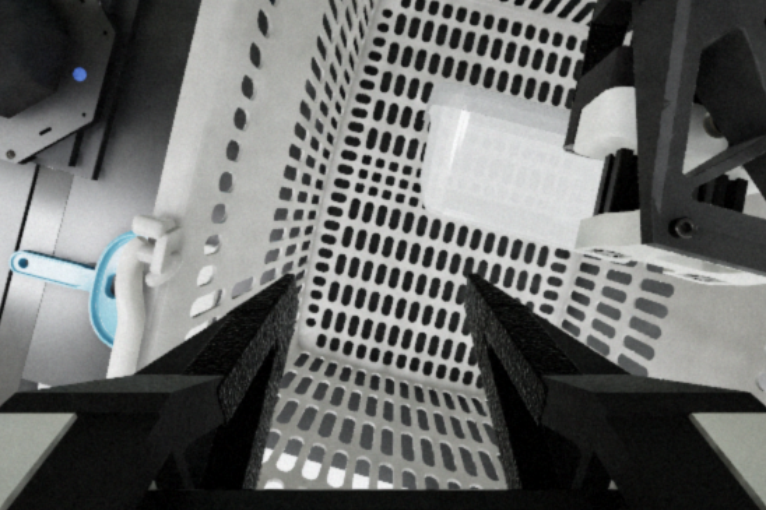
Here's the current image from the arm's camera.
Relative to the gripper, how far over to the left or right is the spot at (58, 206), in mm? Return JSON. Positive means right. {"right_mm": -325}
From the wrist camera view, how far is the spot at (42, 44) from the fingertips, in mm? Return JSON. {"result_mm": 414}
What's the distance from the claw tips to the spot at (294, 90), in mm? Return JSON. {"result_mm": 179}
how far do I still have to push forward to be even with the spot at (58, 206)
I need it in mm. Return JSON. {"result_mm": 267}
